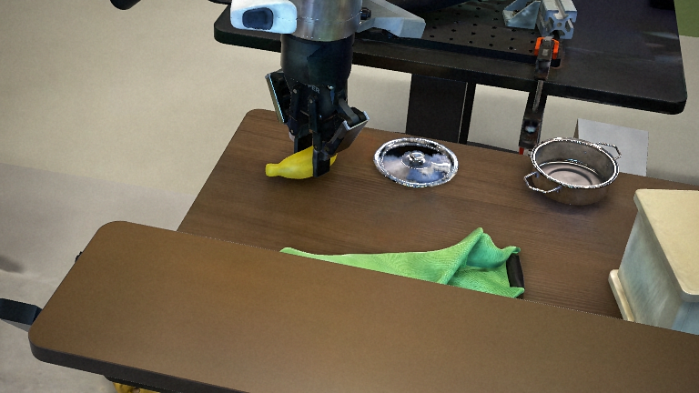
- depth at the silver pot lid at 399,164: 43.6 inches.
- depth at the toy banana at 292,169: 41.6 inches.
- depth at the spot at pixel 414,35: 39.5 inches.
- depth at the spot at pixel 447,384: 26.8 inches.
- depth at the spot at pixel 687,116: 100.8 inches.
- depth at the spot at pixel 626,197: 42.8 inches.
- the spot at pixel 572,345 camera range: 28.2 inches.
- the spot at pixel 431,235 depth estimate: 39.9 inches.
